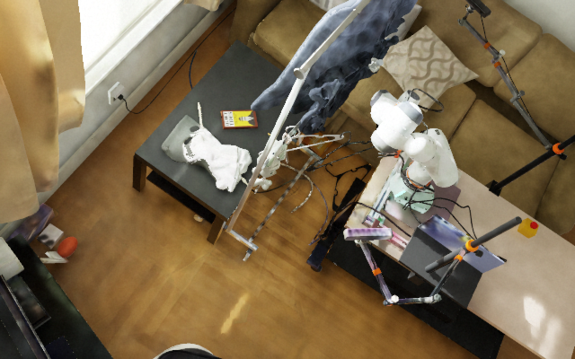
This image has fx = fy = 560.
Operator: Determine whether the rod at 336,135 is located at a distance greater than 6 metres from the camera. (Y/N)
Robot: N.
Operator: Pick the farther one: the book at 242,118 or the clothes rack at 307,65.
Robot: book
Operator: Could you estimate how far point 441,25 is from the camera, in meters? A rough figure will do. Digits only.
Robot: 3.3
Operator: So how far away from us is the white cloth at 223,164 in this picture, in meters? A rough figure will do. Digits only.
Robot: 2.7
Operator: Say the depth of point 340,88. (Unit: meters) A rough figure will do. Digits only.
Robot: 2.6
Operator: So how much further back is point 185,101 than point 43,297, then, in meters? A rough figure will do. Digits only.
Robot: 0.6
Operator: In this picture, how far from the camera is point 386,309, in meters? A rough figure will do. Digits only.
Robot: 3.2
